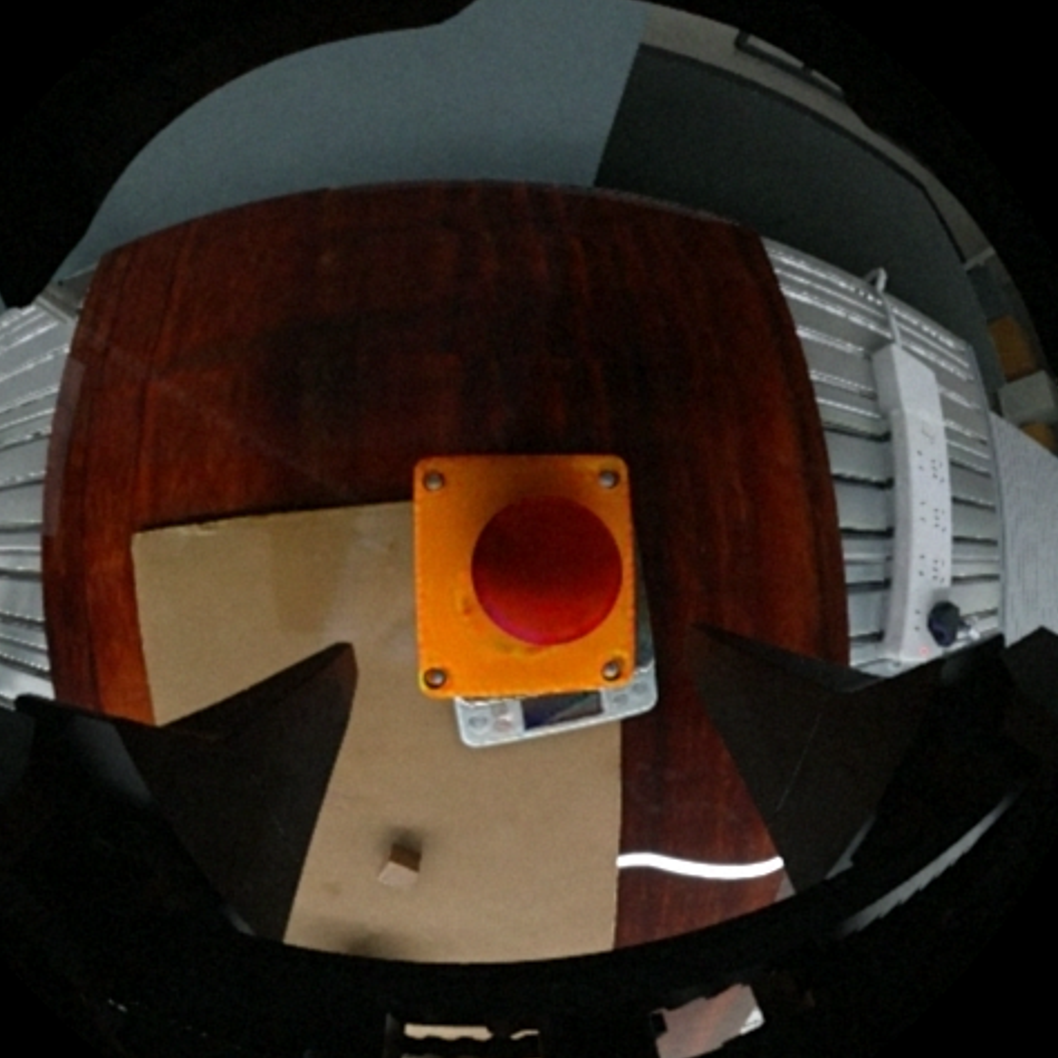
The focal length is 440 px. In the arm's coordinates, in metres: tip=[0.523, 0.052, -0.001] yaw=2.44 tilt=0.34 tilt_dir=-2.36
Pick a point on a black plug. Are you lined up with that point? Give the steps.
Black plug: pixel (945, 617)
Going straight down, the gripper lands at: (513, 639)
Gap right in the picture ≈ 0.337 m
Gap up in the picture ≈ -0.033 m (measured in the arm's xy plane; from this camera angle, the point appears above the landing spot)
Picture right, in the arm's axes = (cos(yaw), sin(yaw)) = (cos(2.44), sin(2.44)) = (-0.764, 0.645)
Picture up, in the arm's axes = (-sin(yaw), cos(yaw)) = (-0.645, -0.764)
Move = gap right × picture right + gap up × picture up = 0.337 × (-0.764, 0.645) + (-0.033) × (-0.645, -0.764) = (-0.236, 0.243) m
New position = tip + move = (0.523, 0.052) + (-0.236, 0.243) = (0.287, 0.295) m
Length of the move = √((-0.236)² + 0.243²) = 0.339 m
Lined up (within 0.02 m)? 0.339 ≥ 0.02, so no
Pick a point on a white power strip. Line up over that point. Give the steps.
White power strip: pixel (900, 409)
Going straight down, the gripper lands at: (513, 639)
Gap right in the picture ≈ 0.330 m
Gap up in the picture ≈ 0.131 m
Picture right, in the arm's axes = (cos(yaw), sin(yaw)) = (cos(2.44), sin(2.44)) = (-0.764, 0.645)
Picture up, in the arm's axes = (-sin(yaw), cos(yaw)) = (-0.645, -0.764)
Move = gap right × picture right + gap up × picture up = 0.330 × (-0.764, 0.645) + 0.131 × (-0.645, -0.764) = (-0.337, 0.113) m
New position = tip + move = (0.523, 0.052) + (-0.337, 0.113) = (0.186, 0.165) m
Length of the move = √((-0.337)² + 0.113²) = 0.355 m
Lined up to begin with (within 0.02 m)? 0.355 ≥ 0.02, so no
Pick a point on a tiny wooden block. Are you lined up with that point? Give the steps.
Tiny wooden block: pixel (400, 867)
Going straight down, the gripper lands at: (513, 639)
Gap right in the picture ≈ -0.060 m
Gap up in the picture ≈ -0.143 m
Picture right, in the arm's axes = (cos(yaw), sin(yaw)) = (cos(2.44), sin(2.44)) = (-0.764, 0.645)
Picture up, in the arm's axes = (-sin(yaw), cos(yaw)) = (-0.645, -0.764)
Move = gap right × picture right + gap up × picture up = -0.060 × (-0.764, 0.645) + (-0.143) × (-0.645, -0.764) = (0.138, 0.071) m
New position = tip + move = (0.523, 0.052) + (0.138, 0.071) = (0.661, 0.123) m
Length of the move = √(0.138² + 0.071²) = 0.155 m
Lined up (within 0.02 m)? 0.155 ≥ 0.02, so no
